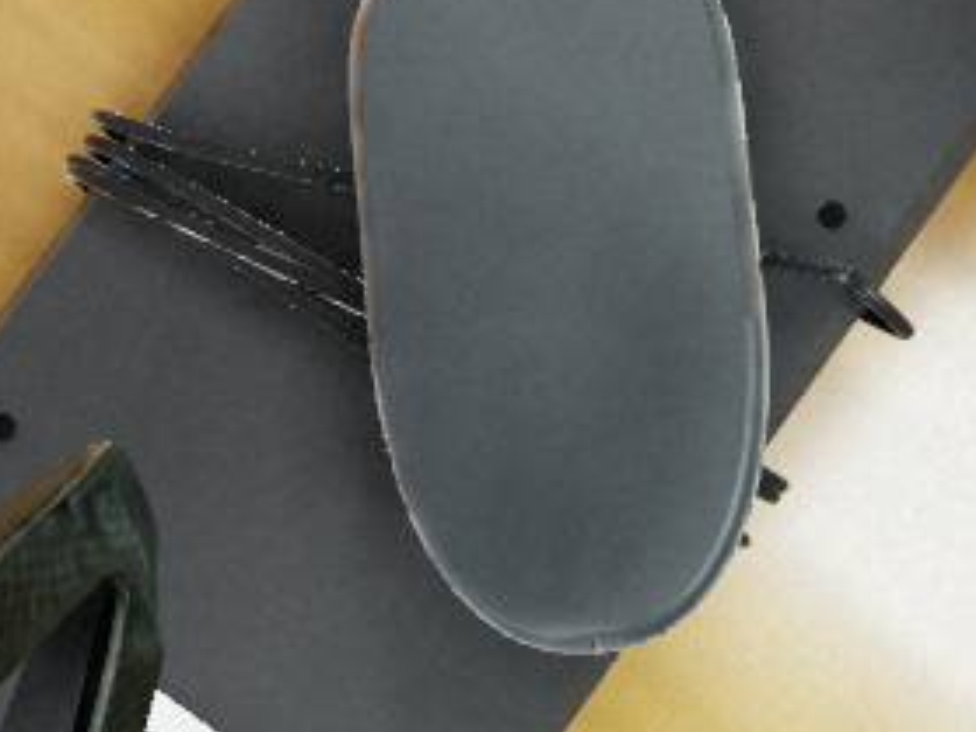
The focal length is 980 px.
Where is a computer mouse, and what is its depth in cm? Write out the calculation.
Pixel: (613, 180)
Edges: (364, 303), (758, 259)
Size in the image = √((758 - 364)² + (303 - 259)²) = 396 px
True size ≈ 5.7 cm
Depth = focal length × true size / size in the image = 980 × 5.7 / 396 = 14.1 cm
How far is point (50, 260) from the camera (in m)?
0.17
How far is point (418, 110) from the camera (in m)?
0.14
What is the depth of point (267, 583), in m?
0.17
